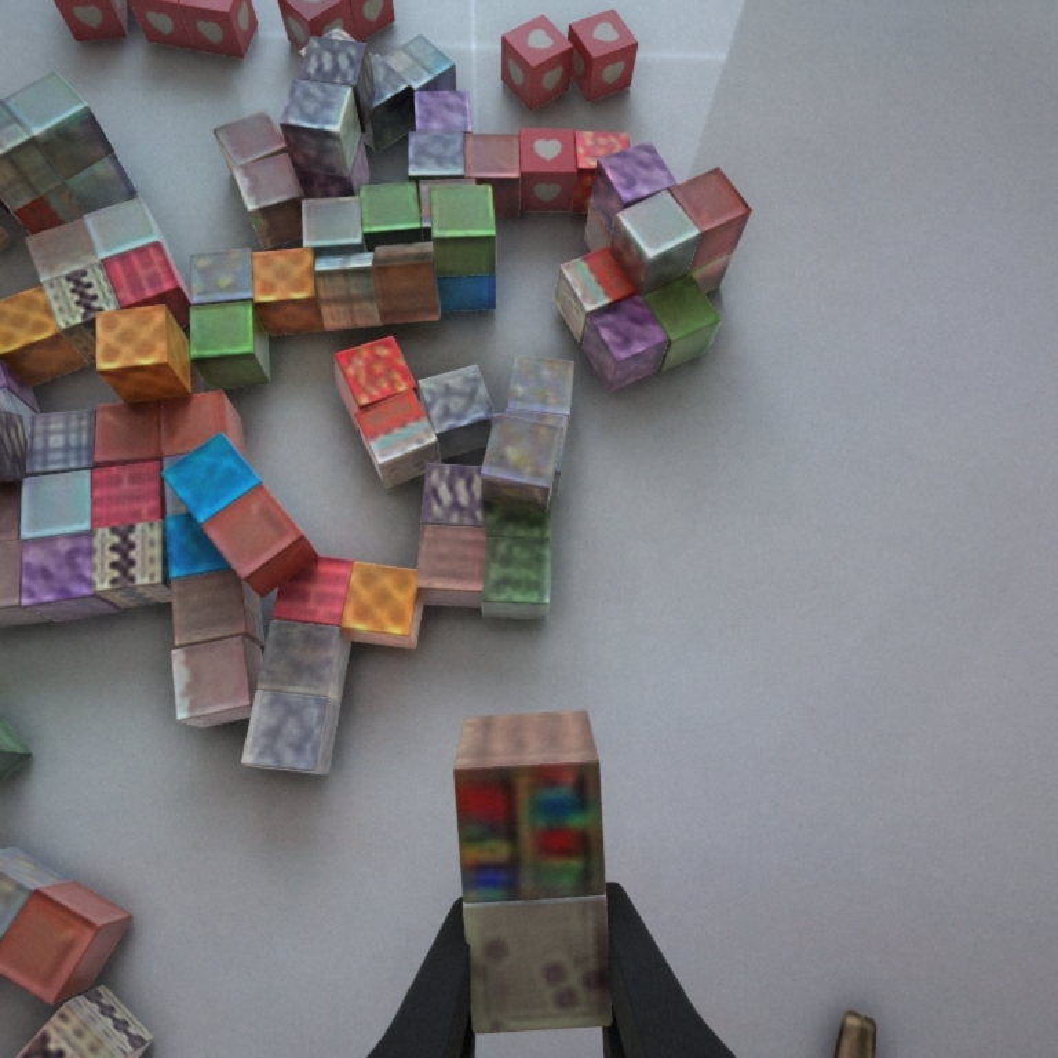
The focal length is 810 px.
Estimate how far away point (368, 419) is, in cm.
25.2
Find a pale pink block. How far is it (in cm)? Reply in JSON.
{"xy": [215, 692], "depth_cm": 22.4}
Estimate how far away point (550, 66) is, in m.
0.31
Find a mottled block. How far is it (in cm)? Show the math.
Location: (526, 486)
Opposite edges: (511, 505), (528, 420)
Apparent size = sqrt((528 - 511)**2 + (505 - 420)**2) = 87 px
True size ~ 2.6 cm
Distance = focal length * true size / apparent size = 810 * 2.6 / 87 = 24.2 cm
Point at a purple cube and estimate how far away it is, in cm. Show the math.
Location: (628, 343)
Opposite edges: (607, 307), (642, 377)
Apparent size = sqrt((642 - 607)**2 + (377 - 307)**2) = 78 px
True size ~ 2.7 cm
Distance = focal length * true size / apparent size = 810 * 2.7 / 78 = 28.0 cm
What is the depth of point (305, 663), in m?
0.23
